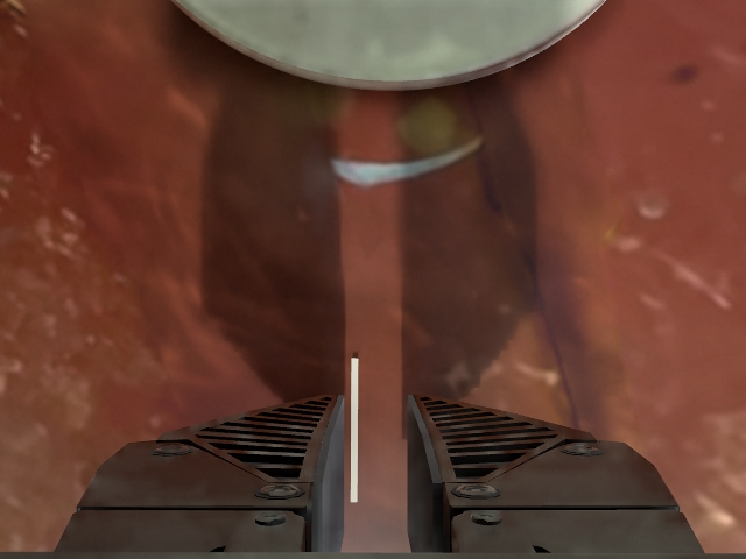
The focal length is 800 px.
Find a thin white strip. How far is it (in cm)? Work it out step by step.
Position in the image: (352, 376)
Edges: (354, 357), (354, 501)
Apparent span = 501 - 357 = 144 px
Physical span ≈ 3.2 cm
Distance = focal length × physical span / apparent span = 800 × 3.2 / 144 = 17.8 cm
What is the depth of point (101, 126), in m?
0.178
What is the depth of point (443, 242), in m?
0.180
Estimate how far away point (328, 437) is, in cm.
11.8
